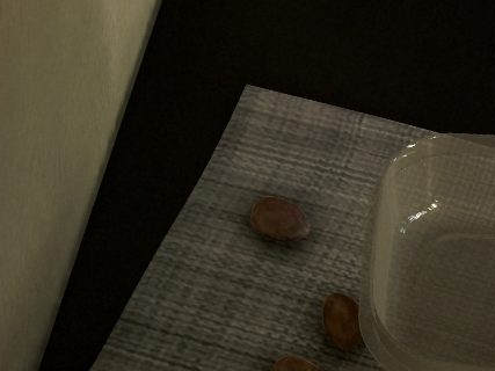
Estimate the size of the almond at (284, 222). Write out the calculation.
True size ≈ 2.0 cm
Endpoints: (252, 208), (308, 233)
Size in the image = √((308 − 252)² + (233 − 208)²) = 61 px
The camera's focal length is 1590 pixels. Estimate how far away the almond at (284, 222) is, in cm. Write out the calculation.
Distance = focal length × true size / size in the image = 1590 × 2.0 / 61 = 52.1 cm
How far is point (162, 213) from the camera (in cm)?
52.1
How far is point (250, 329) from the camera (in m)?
0.490
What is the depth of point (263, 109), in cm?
55.0
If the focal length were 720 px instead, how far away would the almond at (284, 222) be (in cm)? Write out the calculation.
Distance = focal length × true size / size in the image = 720 × 2.0 / 61 = 23.6 cm
